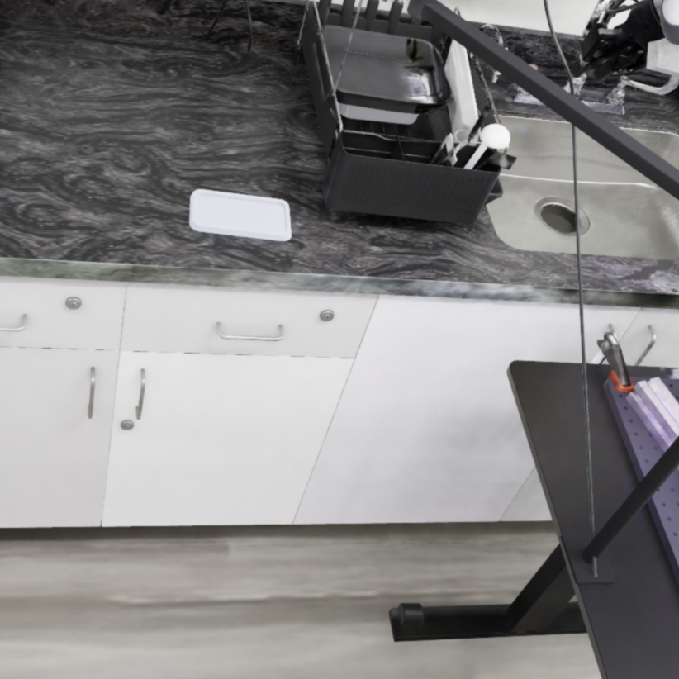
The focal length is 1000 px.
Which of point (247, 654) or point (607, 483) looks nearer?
point (607, 483)

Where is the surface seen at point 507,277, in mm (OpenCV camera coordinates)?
(275, -102, 1645)

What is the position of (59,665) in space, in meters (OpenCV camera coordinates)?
(-0.546, 0.634, 1.922)

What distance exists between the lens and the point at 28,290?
1.49 m

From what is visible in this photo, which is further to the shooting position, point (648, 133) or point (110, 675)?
point (648, 133)

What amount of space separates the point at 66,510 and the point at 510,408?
0.89m

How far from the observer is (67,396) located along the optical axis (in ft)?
5.54

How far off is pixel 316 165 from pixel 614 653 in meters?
0.91

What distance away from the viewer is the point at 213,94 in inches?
70.38

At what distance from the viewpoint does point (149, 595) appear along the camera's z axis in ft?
6.77

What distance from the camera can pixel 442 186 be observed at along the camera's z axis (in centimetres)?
157.0

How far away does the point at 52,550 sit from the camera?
207.8cm

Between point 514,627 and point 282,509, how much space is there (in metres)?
0.58

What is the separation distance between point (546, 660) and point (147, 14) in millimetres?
1561

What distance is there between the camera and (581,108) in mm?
1105

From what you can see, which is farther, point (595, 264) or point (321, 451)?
point (321, 451)

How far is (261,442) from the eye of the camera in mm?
1878
